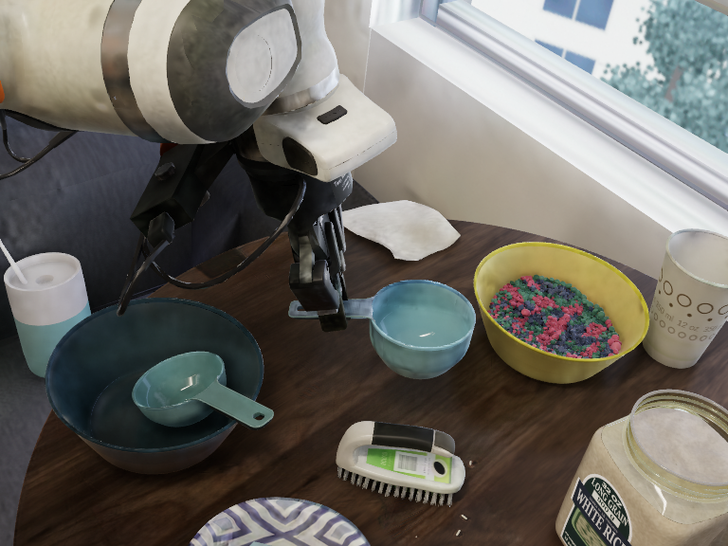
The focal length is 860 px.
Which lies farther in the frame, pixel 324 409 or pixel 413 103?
pixel 413 103

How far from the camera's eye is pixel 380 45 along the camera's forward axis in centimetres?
191.6

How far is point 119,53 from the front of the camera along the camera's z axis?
470 mm

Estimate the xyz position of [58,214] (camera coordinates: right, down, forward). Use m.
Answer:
(-0.573, -0.109, 1.618)

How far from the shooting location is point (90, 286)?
5.777 feet

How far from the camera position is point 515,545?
2.303ft

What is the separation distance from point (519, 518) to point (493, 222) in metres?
1.121

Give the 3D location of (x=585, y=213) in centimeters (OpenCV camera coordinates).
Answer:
(40.3, -10.8, 157.5)

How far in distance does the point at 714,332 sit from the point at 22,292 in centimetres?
115.7

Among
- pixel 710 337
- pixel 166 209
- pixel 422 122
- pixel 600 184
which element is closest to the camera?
pixel 166 209

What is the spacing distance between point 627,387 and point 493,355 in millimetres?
135

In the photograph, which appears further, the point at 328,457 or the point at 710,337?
the point at 710,337

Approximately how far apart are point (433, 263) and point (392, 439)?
1.068 ft

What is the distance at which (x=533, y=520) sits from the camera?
72.3 cm

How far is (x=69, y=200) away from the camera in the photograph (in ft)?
5.320

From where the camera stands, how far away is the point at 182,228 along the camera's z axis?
181.6 centimetres

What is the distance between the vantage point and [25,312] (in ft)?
5.056
